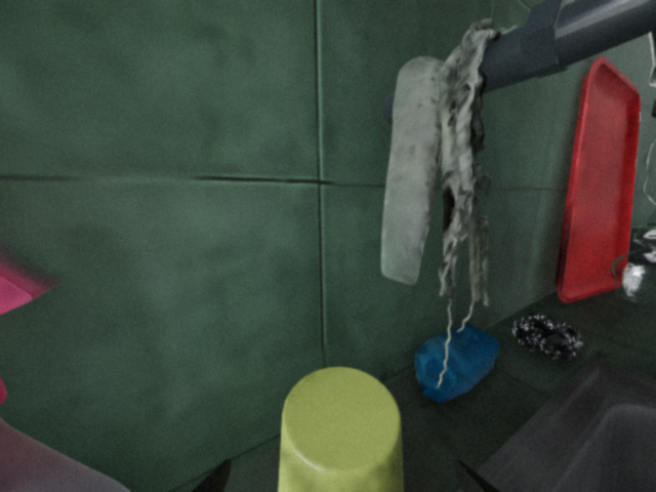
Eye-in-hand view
the black scourer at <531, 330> distance along gripper axis: 18.5 centimetres
the grey rag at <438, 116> left/right of gripper: Right
shift to point the fingers at the point at <477, 262>: Right by 10.6 centimetres; up by 9.1 centimetres
hand move to the point at <402, 112>: Right by 4.4 centimetres; up by 19.2 centimetres; forward by 2.3 centimetres
